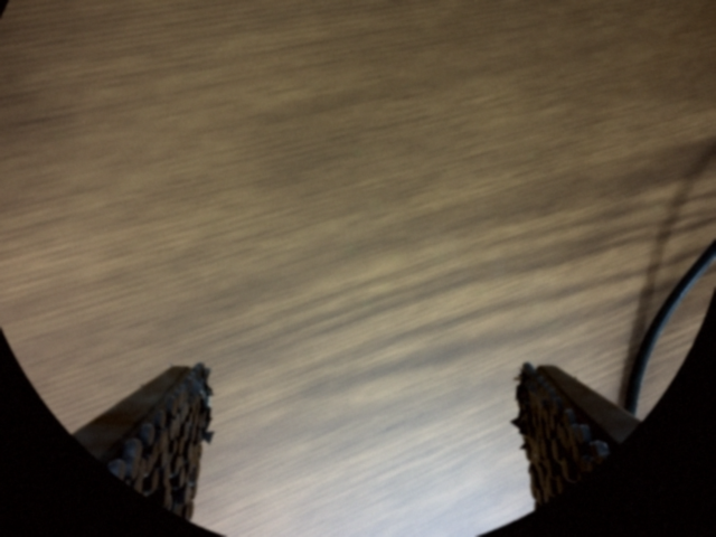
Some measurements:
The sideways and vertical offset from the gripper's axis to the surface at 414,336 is 16mm right and 52mm down.
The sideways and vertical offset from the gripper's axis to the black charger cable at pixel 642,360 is 97mm right and 77mm down.
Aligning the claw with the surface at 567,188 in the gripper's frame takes 70mm right and 23mm down.
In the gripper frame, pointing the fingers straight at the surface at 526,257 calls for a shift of 54mm right and 40mm down.
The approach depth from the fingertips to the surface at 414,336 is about 90mm.
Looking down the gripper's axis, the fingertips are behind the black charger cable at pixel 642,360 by 110mm.
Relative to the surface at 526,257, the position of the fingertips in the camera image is lower.
